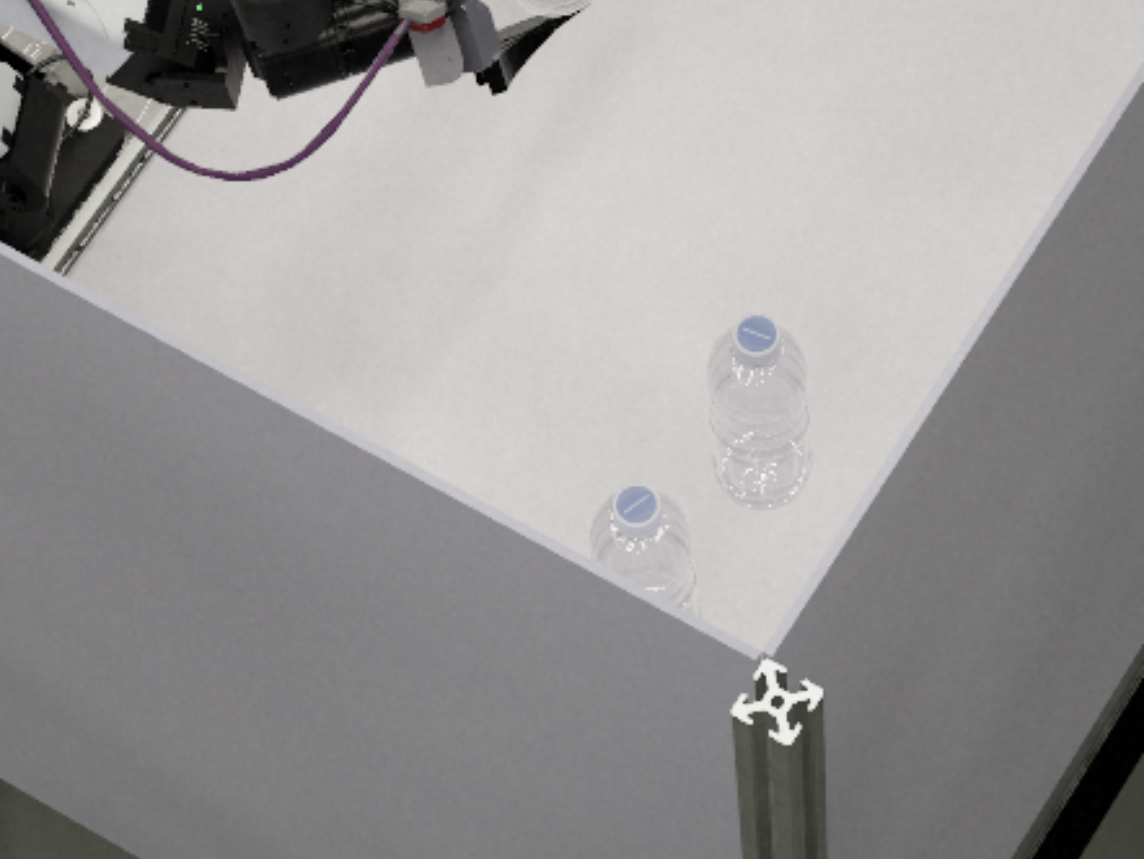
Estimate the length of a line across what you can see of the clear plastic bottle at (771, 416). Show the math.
Real size ~ 6.3 cm
Endpoints: (709, 419), (809, 415)
Apparent size = sqrt((809 - 709)**2 + (419 - 415)**2) = 100 px
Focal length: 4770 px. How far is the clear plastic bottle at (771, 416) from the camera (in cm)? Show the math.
Distance from the camera = focal length * real size / apparent size = 4770 * 6.3 / 100 = 300.5 cm
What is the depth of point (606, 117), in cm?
324.3
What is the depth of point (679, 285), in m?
3.187
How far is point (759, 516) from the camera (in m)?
3.113
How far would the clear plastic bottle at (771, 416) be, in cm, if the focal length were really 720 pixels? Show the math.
Distance from the camera = focal length * real size / apparent size = 720 * 6.3 / 100 = 45.4 cm
